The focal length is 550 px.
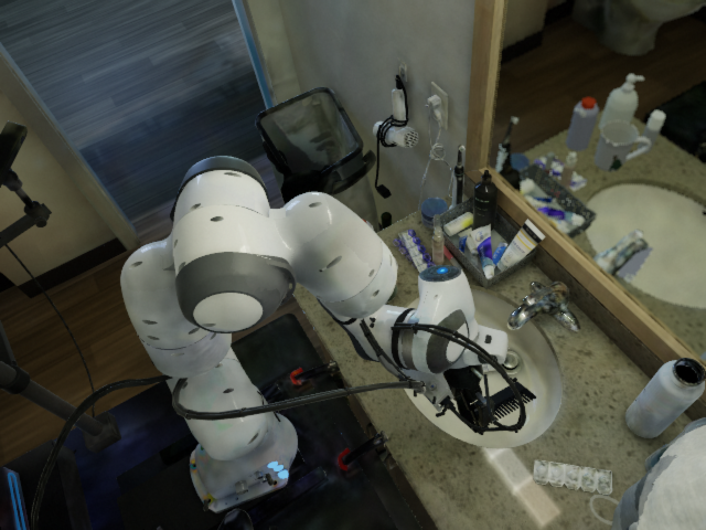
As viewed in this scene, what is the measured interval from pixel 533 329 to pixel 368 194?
1030mm

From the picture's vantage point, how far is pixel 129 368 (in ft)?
7.558

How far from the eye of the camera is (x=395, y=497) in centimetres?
109.3

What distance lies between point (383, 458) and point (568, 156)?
0.749 metres

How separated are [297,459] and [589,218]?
0.771 m

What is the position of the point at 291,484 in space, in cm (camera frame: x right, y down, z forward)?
(-12.5, 44.8, 111.7)

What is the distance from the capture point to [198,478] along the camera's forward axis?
43.01 inches

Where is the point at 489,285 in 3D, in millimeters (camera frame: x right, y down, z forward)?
(327, 49, 1310)

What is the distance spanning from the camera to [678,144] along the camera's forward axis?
2.716 ft

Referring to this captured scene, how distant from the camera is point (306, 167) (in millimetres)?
2326

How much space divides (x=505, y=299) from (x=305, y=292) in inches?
19.53

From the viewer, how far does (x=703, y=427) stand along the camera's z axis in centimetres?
50.8

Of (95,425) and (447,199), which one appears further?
(447,199)

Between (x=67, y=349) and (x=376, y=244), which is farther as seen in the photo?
(x=67, y=349)

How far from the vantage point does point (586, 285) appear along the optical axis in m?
1.198

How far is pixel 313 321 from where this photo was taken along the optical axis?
133.7 cm

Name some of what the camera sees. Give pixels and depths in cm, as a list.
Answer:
- white hair dryer (406, 134): 160.5 cm
- tall white bottle (671, 389): 92.2 cm

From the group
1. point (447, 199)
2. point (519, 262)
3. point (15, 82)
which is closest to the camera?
point (519, 262)
